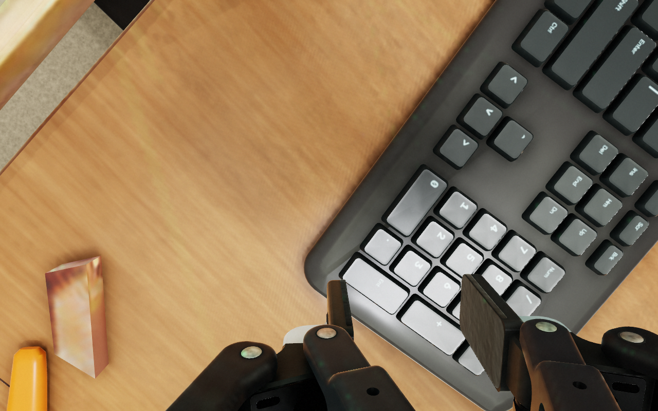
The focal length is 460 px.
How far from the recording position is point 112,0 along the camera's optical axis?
888 mm

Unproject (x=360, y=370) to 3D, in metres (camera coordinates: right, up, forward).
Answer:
(0.006, -0.034, 0.094)

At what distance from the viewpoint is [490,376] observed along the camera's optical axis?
13.7cm

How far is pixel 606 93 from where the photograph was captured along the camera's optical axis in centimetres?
22.4

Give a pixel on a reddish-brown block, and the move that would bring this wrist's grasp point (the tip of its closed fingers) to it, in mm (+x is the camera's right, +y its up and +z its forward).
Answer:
(70, 333), offset (-163, -34, 80)

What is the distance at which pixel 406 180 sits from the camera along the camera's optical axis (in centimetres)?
23.8

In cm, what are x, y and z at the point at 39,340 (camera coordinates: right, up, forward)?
(-16.5, -7.7, 26.3)

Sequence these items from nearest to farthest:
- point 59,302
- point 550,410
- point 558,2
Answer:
point 550,410, point 558,2, point 59,302

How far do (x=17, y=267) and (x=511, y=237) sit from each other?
26.7cm

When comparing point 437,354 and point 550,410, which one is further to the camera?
point 437,354

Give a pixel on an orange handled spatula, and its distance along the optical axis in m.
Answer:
[29, 376], 0.253 m

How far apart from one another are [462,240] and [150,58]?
0.186 meters

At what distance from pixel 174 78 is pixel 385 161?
118 millimetres

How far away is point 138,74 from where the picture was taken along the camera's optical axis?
0.238 metres

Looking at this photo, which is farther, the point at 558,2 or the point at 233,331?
the point at 233,331

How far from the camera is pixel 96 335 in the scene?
0.250 m

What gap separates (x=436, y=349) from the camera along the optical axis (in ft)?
0.818

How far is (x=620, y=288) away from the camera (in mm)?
262

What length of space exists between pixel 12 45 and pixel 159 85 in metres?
0.095
